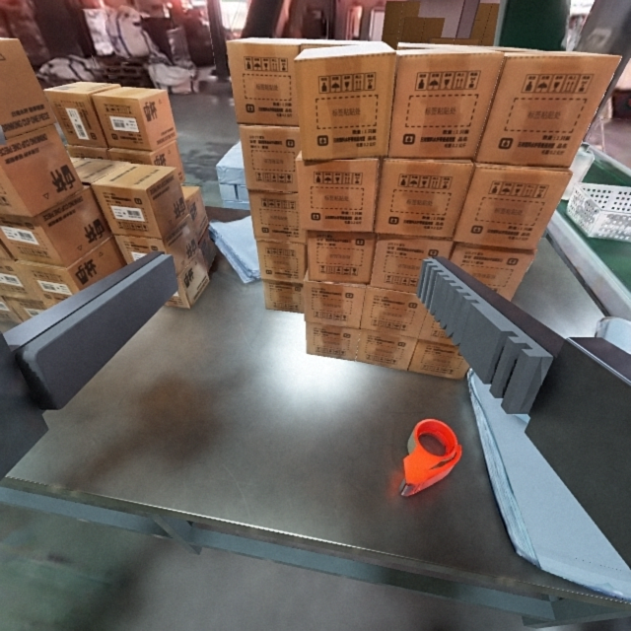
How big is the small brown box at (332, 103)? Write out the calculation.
Physical span ≈ 12.7 cm
Opposite edges: (297, 106), (392, 99)
Span in the image = √((392 - 297)² + (106 - 99)²) = 95 px
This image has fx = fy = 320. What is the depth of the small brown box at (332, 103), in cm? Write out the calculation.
Distance from the camera = focal length · physical span / span in the image = 320 · 12.7 / 95 = 42.8 cm
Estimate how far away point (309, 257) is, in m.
0.618
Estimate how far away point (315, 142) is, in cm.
46.2
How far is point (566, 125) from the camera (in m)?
0.415
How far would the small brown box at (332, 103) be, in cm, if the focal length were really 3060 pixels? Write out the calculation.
Distance from the camera = focal length · physical span / span in the image = 3060 · 12.7 / 95 = 409.1 cm
